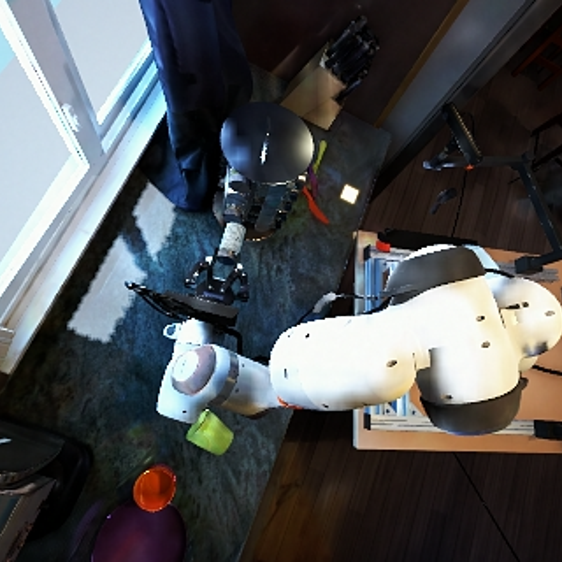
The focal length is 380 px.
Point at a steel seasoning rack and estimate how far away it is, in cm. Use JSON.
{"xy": [252, 146], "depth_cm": 73.7}
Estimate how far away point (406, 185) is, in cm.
233.1
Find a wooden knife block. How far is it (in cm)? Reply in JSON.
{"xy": [324, 74], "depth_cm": 100.2}
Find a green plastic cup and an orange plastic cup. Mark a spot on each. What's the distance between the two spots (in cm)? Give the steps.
Green plastic cup: pixel (218, 439), depth ≈ 84.9 cm
Orange plastic cup: pixel (160, 478), depth ≈ 83.2 cm
Difference across the image ≈ 14.5 cm
Depth difference = 84.9 − 83.2 = 1.7 cm
Total distance = √(difference across the image² + depth difference²) = √(14.5² + 1.7²) = 14.6 cm
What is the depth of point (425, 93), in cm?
111.1
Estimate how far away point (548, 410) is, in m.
1.131
